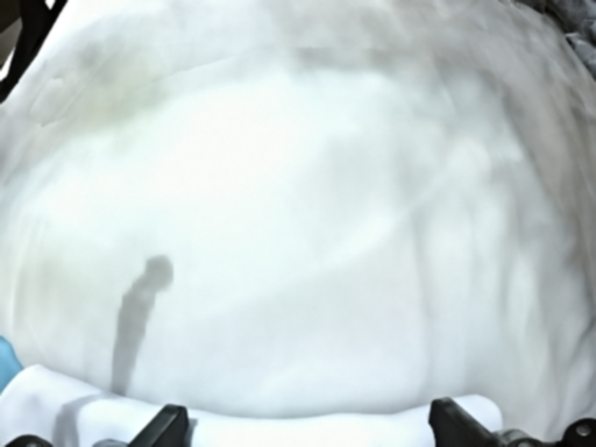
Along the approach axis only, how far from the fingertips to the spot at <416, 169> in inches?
1.1 inches

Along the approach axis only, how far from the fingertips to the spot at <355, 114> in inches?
0.9 inches

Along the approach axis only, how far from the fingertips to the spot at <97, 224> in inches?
0.3 inches

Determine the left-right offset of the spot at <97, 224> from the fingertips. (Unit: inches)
Left by 3.9 inches

